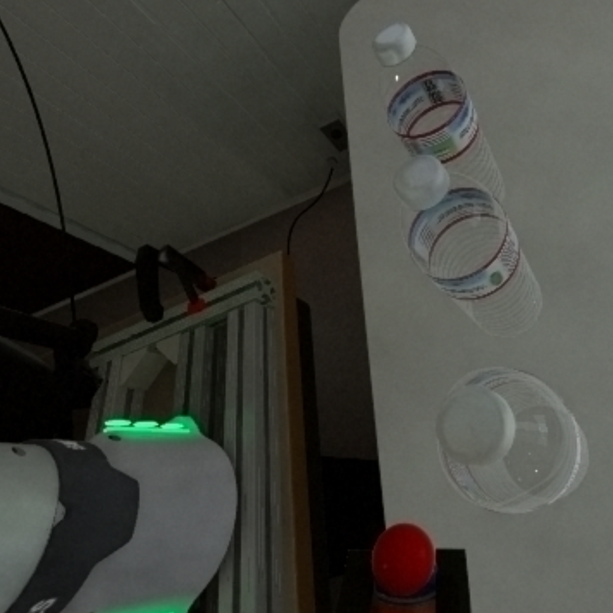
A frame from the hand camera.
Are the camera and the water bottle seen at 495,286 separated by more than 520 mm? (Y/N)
N
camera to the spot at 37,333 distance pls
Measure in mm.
around 663 mm
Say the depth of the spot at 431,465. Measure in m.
around 0.34 m
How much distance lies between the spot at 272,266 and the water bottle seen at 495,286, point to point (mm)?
around 383 mm
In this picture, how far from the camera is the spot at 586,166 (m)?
around 0.33 m
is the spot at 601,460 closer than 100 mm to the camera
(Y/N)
N
